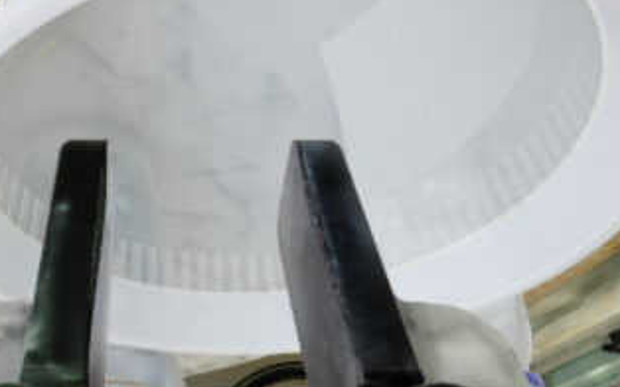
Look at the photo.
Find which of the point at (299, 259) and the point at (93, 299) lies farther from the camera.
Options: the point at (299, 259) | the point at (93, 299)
the point at (299, 259)
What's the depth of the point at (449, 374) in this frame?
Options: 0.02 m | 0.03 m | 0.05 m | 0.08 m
0.08 m
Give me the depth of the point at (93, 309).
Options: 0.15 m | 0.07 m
0.07 m
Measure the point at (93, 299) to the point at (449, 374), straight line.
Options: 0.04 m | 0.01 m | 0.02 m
0.04 m
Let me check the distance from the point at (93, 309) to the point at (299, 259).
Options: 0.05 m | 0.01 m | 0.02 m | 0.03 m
0.03 m
